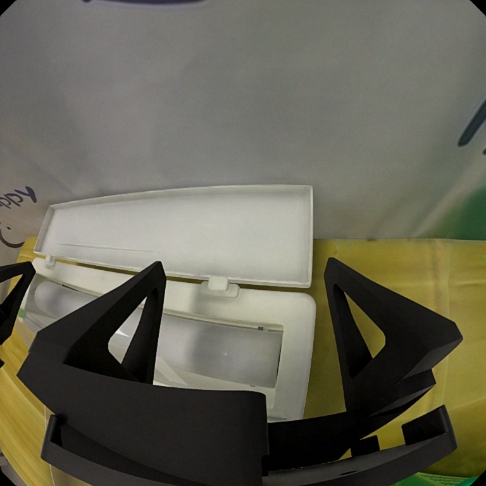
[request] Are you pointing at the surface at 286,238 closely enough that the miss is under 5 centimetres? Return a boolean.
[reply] True
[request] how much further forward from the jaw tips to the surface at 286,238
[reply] 3.9 centimetres.
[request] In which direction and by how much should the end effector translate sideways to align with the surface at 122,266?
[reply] Left 9.9 centimetres.
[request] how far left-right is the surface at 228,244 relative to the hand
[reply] Left 1.1 centimetres.
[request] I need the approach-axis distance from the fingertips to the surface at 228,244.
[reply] 4.4 centimetres.
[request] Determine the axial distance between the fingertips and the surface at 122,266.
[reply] 3.7 centimetres.
